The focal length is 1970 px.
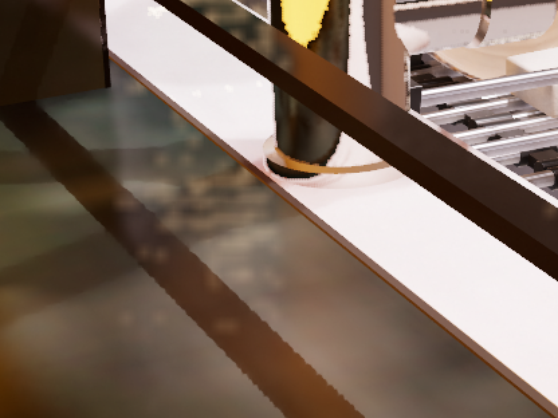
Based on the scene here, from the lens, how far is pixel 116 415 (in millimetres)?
480

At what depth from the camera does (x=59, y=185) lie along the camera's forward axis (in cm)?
62.1

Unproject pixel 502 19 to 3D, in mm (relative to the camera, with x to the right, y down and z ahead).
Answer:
(70, -60, 616)

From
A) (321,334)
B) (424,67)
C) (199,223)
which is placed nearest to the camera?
(321,334)

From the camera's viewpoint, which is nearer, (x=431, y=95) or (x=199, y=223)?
(x=199, y=223)

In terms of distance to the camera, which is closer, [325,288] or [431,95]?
[325,288]

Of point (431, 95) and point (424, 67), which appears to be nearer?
point (431, 95)

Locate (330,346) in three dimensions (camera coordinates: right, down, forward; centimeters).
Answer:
(1.3, 3.5, 50.9)

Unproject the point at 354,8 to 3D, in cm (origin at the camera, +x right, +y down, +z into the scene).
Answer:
(2.3, -6.0, 59.3)

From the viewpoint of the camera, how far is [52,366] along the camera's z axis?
1.660 ft

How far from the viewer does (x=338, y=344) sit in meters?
0.510

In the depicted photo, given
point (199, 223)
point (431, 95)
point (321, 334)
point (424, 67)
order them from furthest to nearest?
point (424, 67) > point (431, 95) > point (199, 223) > point (321, 334)

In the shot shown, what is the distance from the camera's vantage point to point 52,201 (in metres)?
0.609

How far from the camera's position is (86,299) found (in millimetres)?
542

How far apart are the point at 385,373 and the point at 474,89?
1.102ft

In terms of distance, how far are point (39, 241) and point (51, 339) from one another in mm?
66

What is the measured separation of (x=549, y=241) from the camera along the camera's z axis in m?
0.407

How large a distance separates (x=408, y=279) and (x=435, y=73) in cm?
49.0

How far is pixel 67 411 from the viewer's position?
1.584 ft

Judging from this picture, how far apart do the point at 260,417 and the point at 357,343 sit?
0.147 ft

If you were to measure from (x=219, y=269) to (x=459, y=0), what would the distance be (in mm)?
121

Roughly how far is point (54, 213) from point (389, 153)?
0.163 metres

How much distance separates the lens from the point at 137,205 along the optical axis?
1.979 feet
